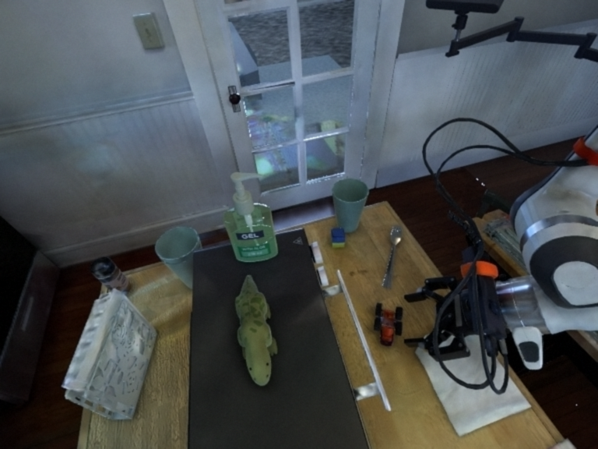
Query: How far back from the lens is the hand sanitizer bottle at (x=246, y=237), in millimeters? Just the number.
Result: 469
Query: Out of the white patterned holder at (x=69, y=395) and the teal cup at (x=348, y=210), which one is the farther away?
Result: teal cup
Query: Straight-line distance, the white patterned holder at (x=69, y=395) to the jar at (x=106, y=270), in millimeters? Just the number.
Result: 269
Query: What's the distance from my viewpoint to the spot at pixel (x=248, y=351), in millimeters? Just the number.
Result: 379
